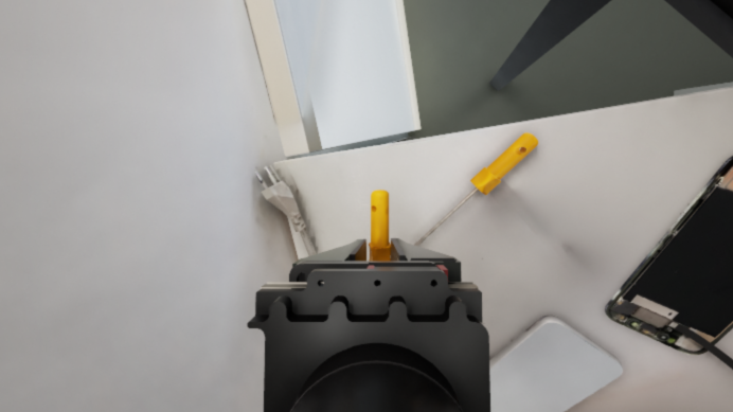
Is the target, the black phone display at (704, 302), left or right of where the fingers are?
[a] left
[b] right
Answer:
b
Teleop check: in the wrist view, should I jog up or down to line up with the black phone display, and how far?
[a] 35 mm up
[b] 35 mm down
Answer:
b
Measure how far the grey power cord sits above or below the gripper's centerline in the wrist view.
[a] 32 mm down
[b] 32 mm up
Answer:
b
What left-right shift would put the TCP in line with the grey power cord?
[a] 89 mm to the left
[b] 89 mm to the right
Answer:
a
How far to go forward till I'm level with the grey power cord?
[a] 69 mm
[b] 43 mm
[c] 27 mm
Answer:
a
